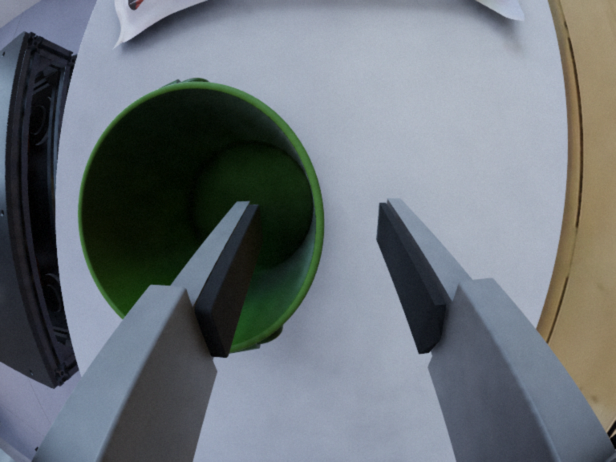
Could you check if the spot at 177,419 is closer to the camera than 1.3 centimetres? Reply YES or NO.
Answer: NO
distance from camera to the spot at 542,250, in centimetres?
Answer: The depth is 15.8 centimetres.
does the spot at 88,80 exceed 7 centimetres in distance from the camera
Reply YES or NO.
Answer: YES
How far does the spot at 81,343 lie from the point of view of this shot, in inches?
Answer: 7.0 inches or so.
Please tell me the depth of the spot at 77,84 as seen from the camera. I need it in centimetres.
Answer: Depth: 14.6 centimetres.
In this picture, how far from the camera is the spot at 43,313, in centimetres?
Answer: I'd estimate 25.2 centimetres.
